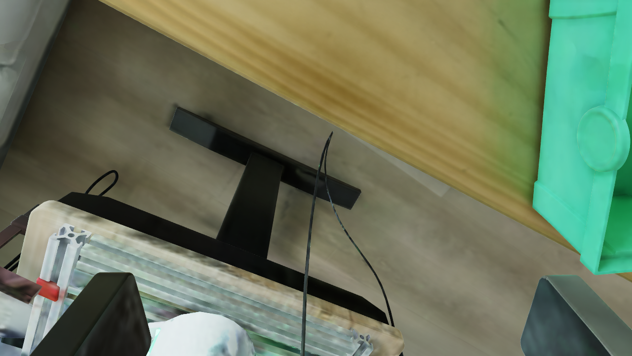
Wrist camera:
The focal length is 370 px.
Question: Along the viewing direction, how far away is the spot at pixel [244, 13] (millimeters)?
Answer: approx. 188mm

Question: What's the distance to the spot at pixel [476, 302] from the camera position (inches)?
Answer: approx. 58.1in

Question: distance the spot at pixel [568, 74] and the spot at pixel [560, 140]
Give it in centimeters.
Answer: approx. 3.4cm

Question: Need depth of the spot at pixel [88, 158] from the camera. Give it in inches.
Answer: approx. 47.6in

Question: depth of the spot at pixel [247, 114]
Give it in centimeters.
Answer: approx. 115.7cm

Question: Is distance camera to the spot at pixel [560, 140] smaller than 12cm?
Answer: no

